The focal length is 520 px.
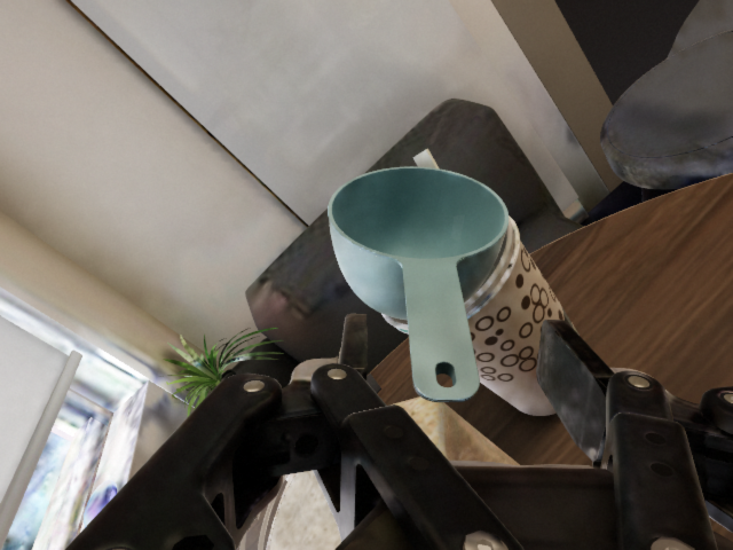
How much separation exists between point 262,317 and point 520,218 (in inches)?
33.32

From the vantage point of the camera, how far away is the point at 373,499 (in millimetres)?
97

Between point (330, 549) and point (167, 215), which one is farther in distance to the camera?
point (167, 215)

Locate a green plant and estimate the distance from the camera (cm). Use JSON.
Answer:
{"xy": [210, 371], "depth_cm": 150.1}

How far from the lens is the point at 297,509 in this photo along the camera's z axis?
22.8cm

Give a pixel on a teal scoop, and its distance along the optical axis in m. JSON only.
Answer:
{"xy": [389, 256], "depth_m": 0.228}

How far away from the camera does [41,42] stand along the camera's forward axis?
1376 millimetres

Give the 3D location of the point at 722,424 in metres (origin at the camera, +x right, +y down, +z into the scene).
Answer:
(0.076, 0.032, 0.111)

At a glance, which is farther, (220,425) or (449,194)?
(449,194)

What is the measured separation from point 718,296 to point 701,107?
122.3 centimetres

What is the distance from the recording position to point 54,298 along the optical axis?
141.7 centimetres

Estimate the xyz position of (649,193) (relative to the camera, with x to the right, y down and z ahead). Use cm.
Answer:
(80.8, -23.4, 148.2)

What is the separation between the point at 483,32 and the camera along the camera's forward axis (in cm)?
164.9

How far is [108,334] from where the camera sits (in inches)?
58.74

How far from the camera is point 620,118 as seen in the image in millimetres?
1442

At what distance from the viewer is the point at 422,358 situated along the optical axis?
0.187 m

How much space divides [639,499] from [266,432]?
0.230 feet

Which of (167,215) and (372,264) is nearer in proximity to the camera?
(372,264)

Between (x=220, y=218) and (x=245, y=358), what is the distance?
0.521 metres
